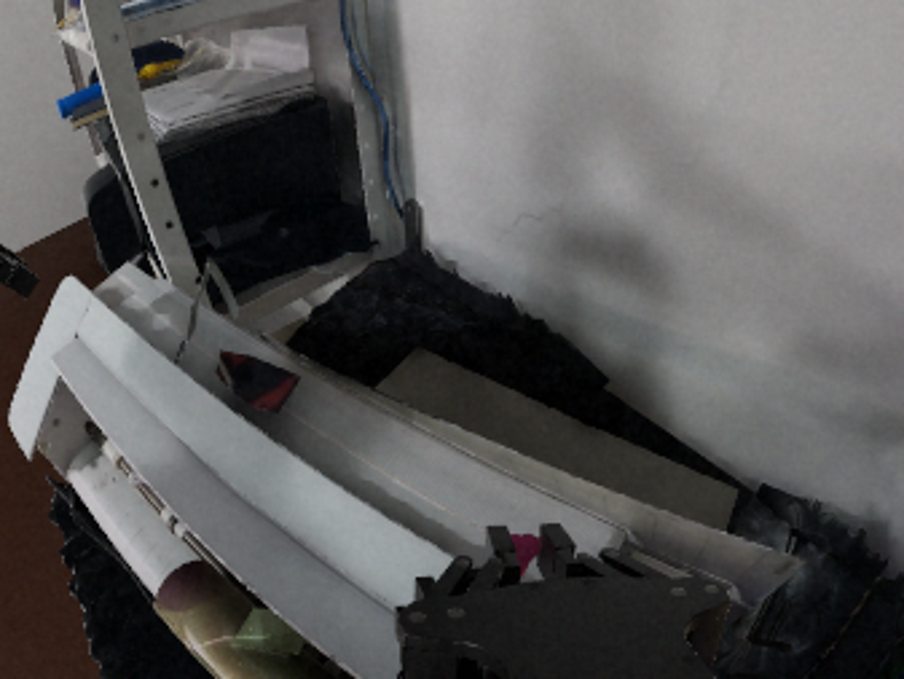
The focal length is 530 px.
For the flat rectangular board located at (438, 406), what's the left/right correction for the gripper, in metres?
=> left: 0.016 metres
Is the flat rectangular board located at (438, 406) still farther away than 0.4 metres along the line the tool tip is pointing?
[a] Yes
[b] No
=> b
